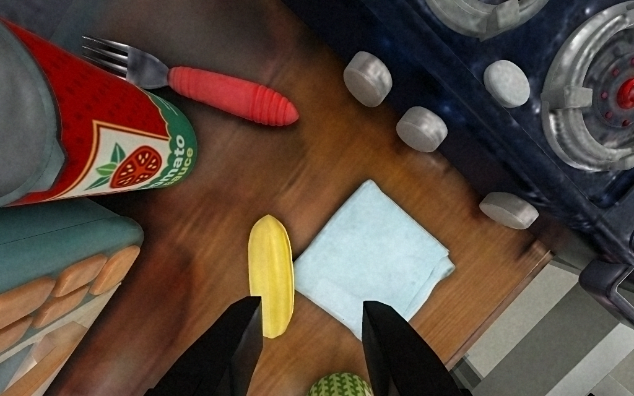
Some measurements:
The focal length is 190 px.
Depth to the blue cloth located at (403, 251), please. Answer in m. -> 0.148 m
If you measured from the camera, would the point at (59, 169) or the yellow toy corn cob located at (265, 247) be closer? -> the point at (59, 169)
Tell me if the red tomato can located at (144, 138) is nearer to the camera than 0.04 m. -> no
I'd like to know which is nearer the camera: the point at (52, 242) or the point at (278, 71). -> the point at (52, 242)
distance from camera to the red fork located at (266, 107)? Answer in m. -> 0.116 m
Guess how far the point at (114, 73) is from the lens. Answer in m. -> 0.121 m
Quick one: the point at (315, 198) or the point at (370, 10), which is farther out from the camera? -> the point at (315, 198)
